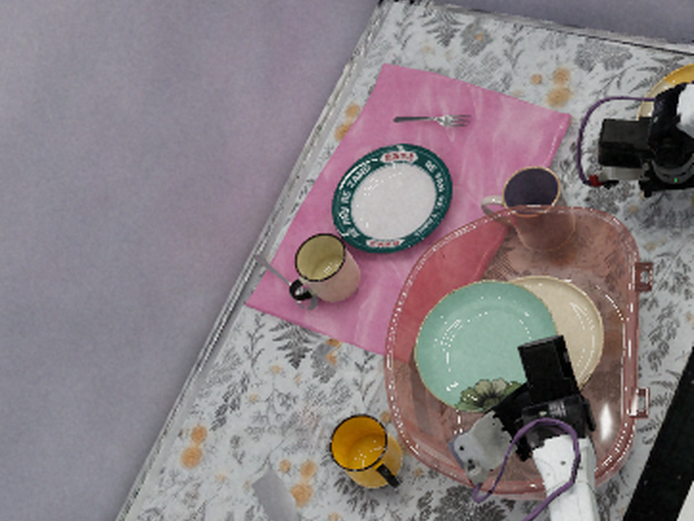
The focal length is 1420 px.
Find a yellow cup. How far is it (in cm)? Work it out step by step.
Position in the image: (376, 449)
Opposite edges: (339, 423), (400, 484)
Apparent size = sqrt((400 - 339)**2 + (484 - 423)**2) = 86 px
Physical size ~ 12.9 cm
Depth = focal length * physical size / apparent size = 1420 * 12.9 / 86 = 213.0 cm
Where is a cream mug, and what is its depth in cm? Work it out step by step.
Position in the image: (324, 274)
Opposite edges: (324, 300), (327, 233)
Apparent size = sqrt((327 - 324)**2 + (300 - 233)**2) = 67 px
Physical size ~ 10.5 cm
Depth = focal length * physical size / apparent size = 1420 * 10.5 / 67 = 222.5 cm
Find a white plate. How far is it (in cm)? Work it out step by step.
Position in the image: (390, 219)
Opposite edges: (347, 242), (435, 155)
Apparent size = sqrt((435 - 347)**2 + (242 - 155)**2) = 124 px
Physical size ~ 20.0 cm
Depth = focal length * physical size / apparent size = 1420 * 20.0 / 124 = 229.0 cm
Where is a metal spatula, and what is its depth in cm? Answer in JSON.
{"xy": [282, 510], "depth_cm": 214.9}
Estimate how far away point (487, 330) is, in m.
1.980
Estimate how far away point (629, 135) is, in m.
1.906
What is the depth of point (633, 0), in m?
2.222
